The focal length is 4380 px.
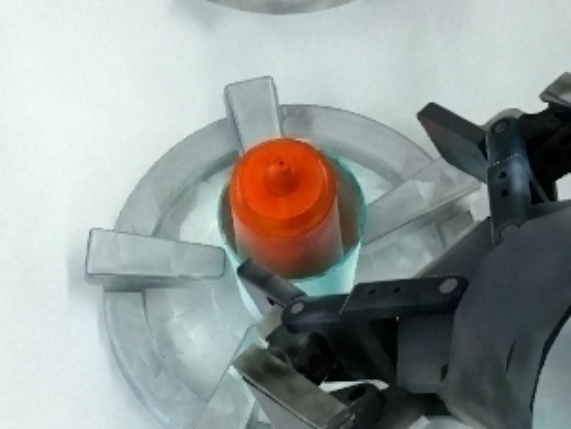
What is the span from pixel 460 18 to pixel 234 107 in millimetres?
94

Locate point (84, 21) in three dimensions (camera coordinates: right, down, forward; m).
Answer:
(-0.071, -0.068, 1.548)

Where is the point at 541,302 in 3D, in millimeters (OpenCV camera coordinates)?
(71, 25, 1216)

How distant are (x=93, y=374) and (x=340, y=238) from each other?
0.351 ft

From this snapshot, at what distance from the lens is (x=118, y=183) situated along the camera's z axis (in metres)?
1.526

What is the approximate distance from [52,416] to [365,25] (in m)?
0.180

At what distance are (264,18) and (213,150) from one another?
5.9 cm

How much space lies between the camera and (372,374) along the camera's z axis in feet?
4.298

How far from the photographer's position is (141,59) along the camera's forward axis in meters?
1.542

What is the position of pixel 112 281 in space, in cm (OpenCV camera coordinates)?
(-5.9, 2.3, 149.2)

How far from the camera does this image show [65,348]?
1.505 meters

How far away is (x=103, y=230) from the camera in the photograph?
149.2 cm

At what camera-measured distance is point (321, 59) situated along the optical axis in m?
1.541

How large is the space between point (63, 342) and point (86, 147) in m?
0.072

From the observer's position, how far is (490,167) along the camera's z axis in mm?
1310

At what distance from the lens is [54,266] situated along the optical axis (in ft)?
4.974

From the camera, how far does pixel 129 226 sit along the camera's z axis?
1.508m
